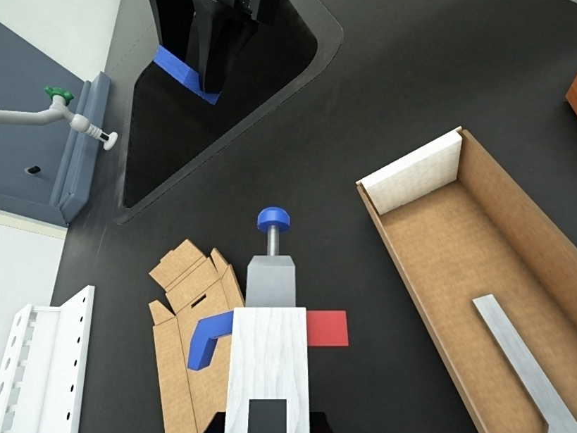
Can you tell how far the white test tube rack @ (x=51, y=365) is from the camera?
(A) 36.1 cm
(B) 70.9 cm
A

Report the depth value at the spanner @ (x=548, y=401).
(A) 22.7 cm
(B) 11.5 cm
B

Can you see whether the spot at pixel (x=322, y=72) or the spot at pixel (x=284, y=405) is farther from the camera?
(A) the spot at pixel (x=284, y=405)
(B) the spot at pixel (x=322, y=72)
B

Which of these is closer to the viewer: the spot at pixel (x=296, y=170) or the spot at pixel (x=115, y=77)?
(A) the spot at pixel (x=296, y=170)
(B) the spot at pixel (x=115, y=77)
A

